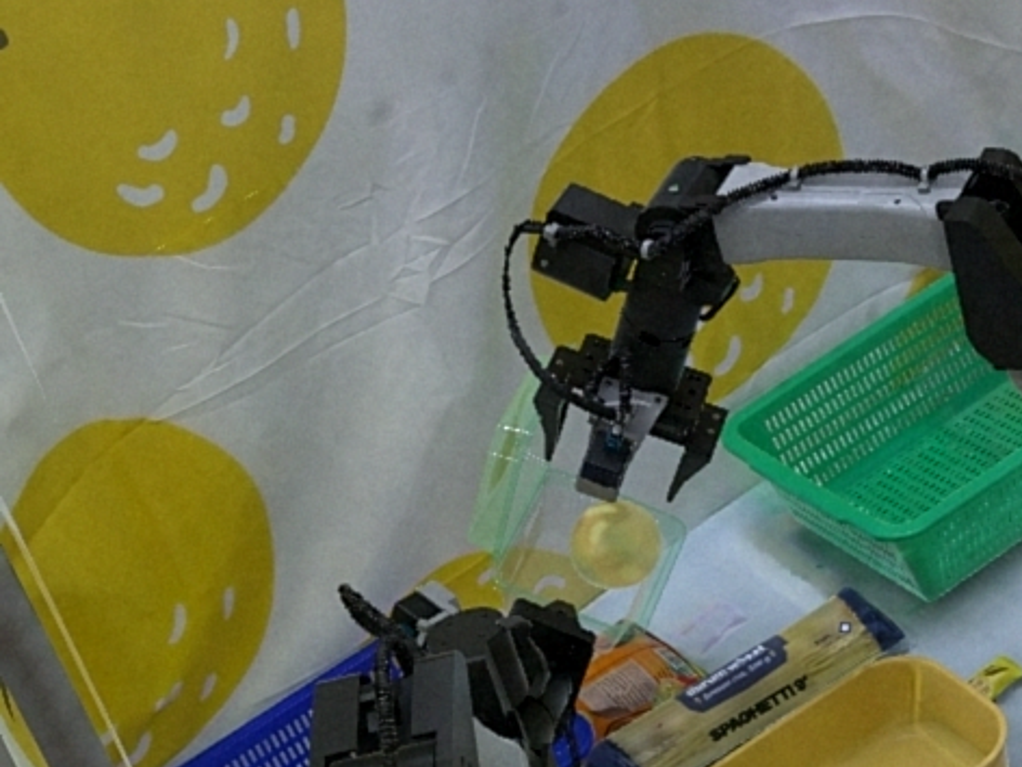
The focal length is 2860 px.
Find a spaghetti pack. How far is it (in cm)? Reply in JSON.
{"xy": [641, 759], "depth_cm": 222.3}
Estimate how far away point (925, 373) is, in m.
2.533
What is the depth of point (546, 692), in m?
2.028
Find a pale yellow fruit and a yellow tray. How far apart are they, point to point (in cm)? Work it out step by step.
Pale yellow fruit: at (607, 551), depth ≈ 221.5 cm
Yellow tray: at (875, 733), depth ≈ 220.8 cm
Gap across the image ≈ 25.0 cm
Depth gap = 221.5 - 220.8 = 0.7 cm
Total distance = √(gap across the image² + depth gap²) = √(25.0² + 0.7²) = 25.0 cm
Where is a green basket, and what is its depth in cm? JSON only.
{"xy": [903, 551], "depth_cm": 229.3}
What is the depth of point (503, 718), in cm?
194.5
